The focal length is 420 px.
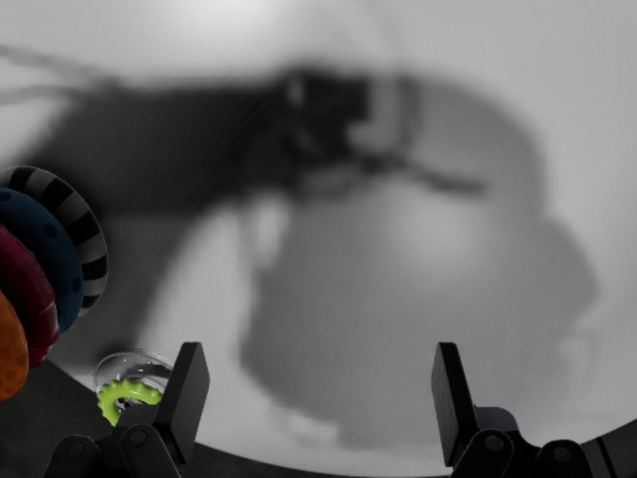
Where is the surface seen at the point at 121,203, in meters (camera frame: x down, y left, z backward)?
(-0.022, 0.113, -0.225)

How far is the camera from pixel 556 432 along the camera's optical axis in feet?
1.046

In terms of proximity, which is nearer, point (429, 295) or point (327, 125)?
point (327, 125)

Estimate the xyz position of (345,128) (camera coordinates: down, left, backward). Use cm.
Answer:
(-5.5, -1.3, -20.5)

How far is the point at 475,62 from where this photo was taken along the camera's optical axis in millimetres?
187

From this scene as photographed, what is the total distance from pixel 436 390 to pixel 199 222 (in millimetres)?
156

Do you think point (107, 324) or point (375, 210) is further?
point (107, 324)

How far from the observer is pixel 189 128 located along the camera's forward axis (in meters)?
0.206

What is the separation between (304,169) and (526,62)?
128 millimetres

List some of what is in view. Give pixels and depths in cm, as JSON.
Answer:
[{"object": "yellow green ring", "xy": [115, 393], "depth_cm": 25.0}]

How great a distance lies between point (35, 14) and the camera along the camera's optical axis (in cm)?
17.3

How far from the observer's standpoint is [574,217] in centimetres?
22.2

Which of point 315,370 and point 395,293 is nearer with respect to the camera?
point 395,293

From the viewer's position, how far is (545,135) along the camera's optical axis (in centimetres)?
20.1

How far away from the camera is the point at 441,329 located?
261 mm

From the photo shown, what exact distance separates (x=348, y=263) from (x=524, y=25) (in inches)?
6.36

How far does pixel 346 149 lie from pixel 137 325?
0.588ft

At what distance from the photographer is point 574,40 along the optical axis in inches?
6.94
